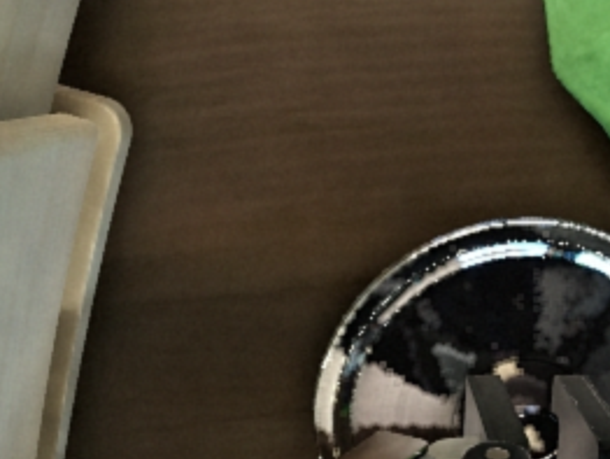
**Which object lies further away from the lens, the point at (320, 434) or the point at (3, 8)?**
the point at (320, 434)

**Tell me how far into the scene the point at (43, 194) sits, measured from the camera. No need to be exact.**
Looks like 13cm.

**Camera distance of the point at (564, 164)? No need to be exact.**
Somewhere near 16cm.

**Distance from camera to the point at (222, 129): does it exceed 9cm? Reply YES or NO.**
YES.

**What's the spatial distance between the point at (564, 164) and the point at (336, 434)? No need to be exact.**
The distance is about 8cm.

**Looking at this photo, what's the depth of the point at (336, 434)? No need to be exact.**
Approximately 17cm.

